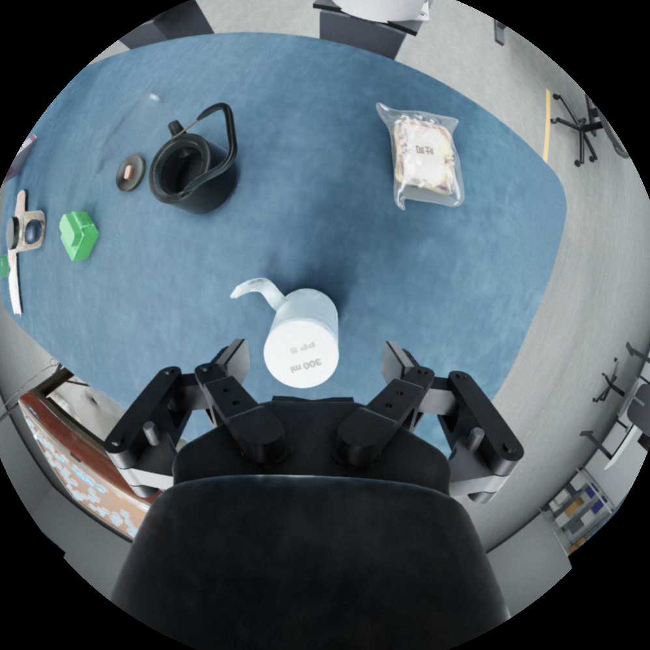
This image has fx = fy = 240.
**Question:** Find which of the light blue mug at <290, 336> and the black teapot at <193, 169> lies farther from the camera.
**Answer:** black teapot

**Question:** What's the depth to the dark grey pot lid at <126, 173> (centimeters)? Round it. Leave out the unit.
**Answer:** 21

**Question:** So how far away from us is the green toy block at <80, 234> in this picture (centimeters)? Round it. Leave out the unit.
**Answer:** 20

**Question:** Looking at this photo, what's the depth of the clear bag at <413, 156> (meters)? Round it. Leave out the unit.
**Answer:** 0.21

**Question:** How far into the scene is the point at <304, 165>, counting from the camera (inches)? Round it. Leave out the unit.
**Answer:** 9

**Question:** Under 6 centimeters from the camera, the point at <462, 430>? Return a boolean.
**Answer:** false

